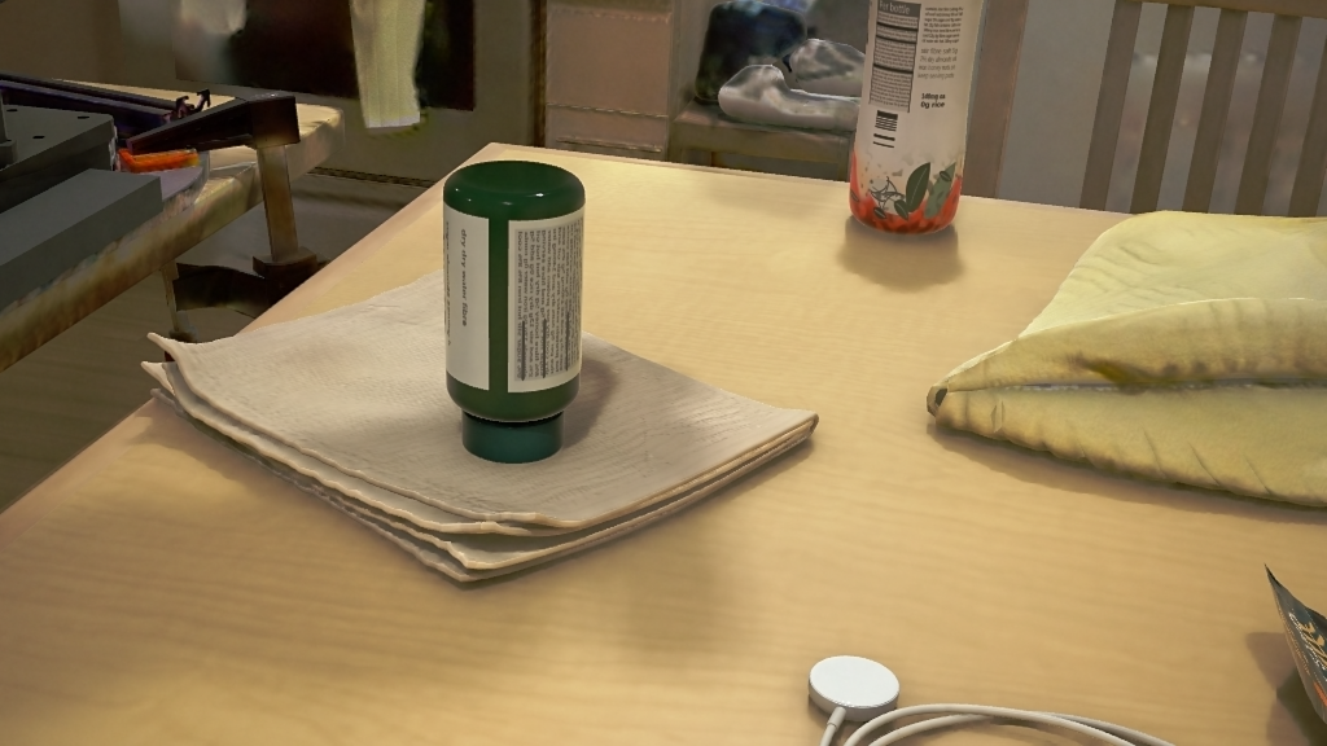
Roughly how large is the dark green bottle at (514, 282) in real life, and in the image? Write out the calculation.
Real size ≈ 9.5 cm
Opposite edges: (514, 160), (514, 424)
Size in the image = 424 - 160 = 264 px
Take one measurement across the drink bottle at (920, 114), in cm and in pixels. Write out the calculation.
Real size ≈ 6.0 cm
Opposite edges: (859, 108), (966, 120)
Size in the image = √((966 - 859)² + (120 - 108)²) = 108 px
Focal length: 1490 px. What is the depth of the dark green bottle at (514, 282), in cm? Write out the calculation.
Depth = focal length · real size / size in the image = 1490 · 9.5 / 264 = 53.6 cm
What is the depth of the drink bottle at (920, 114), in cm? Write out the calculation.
Depth = focal length · real size / size in the image = 1490 · 6.0 / 108 = 82.8 cm
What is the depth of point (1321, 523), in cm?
57.1
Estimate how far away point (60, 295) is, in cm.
69.8
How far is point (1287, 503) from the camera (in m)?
0.58
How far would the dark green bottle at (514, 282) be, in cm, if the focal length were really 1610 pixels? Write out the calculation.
Depth = focal length · real size / size in the image = 1610 · 9.5 / 264 = 57.9 cm
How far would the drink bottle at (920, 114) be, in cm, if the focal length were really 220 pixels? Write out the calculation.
Depth = focal length · real size / size in the image = 220 · 6.0 / 108 = 12.2 cm
